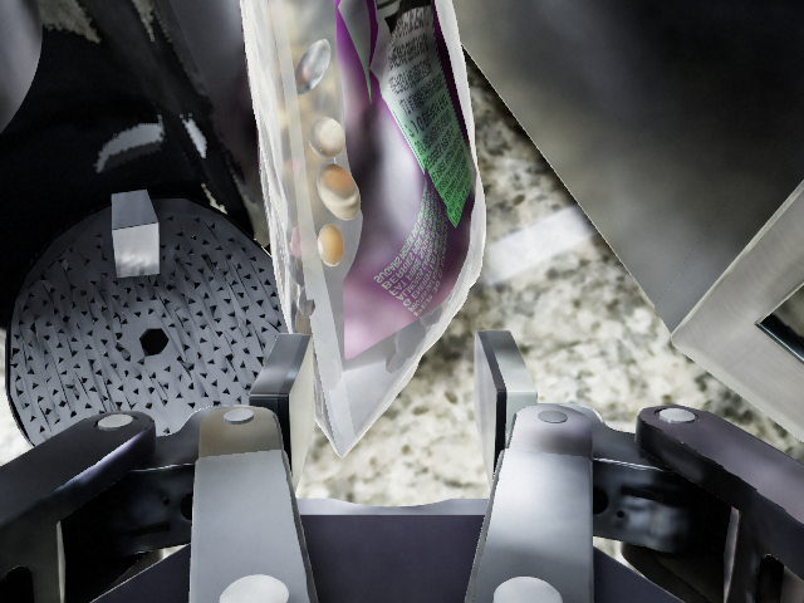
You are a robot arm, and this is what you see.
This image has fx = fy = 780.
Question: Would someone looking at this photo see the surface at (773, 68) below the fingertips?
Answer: no

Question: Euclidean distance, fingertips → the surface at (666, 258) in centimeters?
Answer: 14.7 cm

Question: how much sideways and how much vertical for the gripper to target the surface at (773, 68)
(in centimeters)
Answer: right: 8.9 cm, up: 6.4 cm

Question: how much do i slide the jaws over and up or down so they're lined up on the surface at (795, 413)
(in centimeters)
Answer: right: 13.4 cm, down: 4.8 cm

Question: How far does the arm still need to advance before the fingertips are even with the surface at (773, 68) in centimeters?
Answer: 3.0 cm

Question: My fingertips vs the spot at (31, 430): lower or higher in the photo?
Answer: higher

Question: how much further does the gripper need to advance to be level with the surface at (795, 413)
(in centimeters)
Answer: 7.9 cm

